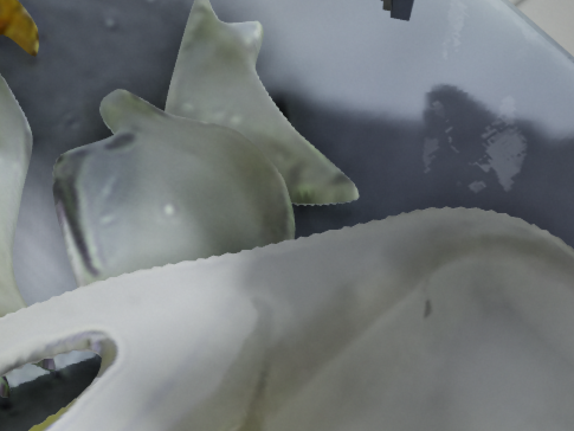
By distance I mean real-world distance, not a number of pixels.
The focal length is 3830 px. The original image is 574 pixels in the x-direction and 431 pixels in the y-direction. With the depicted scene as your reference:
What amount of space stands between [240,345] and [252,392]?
0.51 inches

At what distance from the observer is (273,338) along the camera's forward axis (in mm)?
903

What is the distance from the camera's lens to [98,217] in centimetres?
93.7

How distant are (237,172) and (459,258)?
0.063 metres

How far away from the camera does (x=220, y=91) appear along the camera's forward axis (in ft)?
3.150

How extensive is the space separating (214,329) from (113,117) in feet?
0.260

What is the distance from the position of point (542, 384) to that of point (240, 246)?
0.266 feet

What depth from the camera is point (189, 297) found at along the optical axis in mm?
908

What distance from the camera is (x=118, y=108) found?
3.139ft

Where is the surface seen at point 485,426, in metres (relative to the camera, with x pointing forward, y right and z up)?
(0.909, 0.047, -0.050)

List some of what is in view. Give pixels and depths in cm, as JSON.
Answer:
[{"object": "yellow-orange scrap", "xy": [11, 15], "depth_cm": 98.1}, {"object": "pale onion scrap", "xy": [224, 198], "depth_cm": 94.0}]

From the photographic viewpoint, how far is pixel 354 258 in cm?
91.6

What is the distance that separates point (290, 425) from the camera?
900mm

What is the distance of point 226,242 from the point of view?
933 mm

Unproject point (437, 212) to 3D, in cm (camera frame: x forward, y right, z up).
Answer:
(92.4, 3.6, 0.1)
